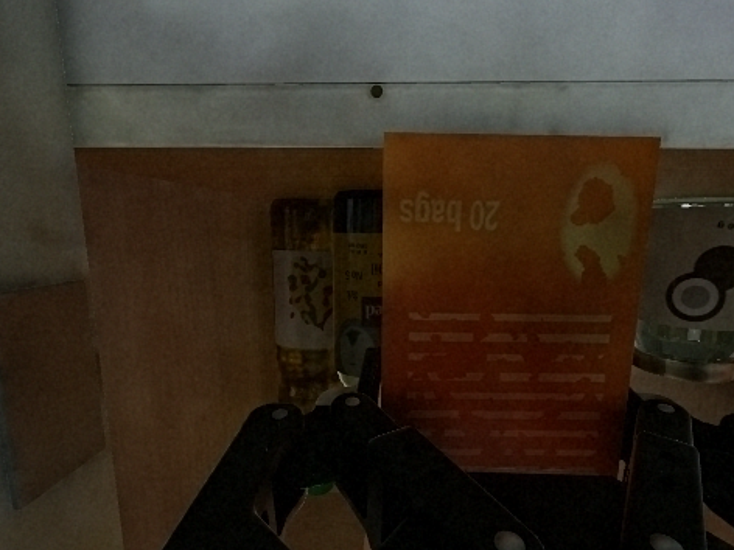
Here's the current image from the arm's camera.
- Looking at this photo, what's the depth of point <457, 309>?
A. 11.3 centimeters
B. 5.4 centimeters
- A. 11.3 centimeters
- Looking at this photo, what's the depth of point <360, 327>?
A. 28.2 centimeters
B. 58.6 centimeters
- A. 28.2 centimeters
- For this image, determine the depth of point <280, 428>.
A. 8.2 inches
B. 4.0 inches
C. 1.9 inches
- B. 4.0 inches
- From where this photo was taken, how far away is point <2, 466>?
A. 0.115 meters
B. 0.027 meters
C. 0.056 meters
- A. 0.115 meters
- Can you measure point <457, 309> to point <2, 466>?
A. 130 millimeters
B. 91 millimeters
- A. 130 millimeters
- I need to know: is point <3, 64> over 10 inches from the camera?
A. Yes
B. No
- B. No
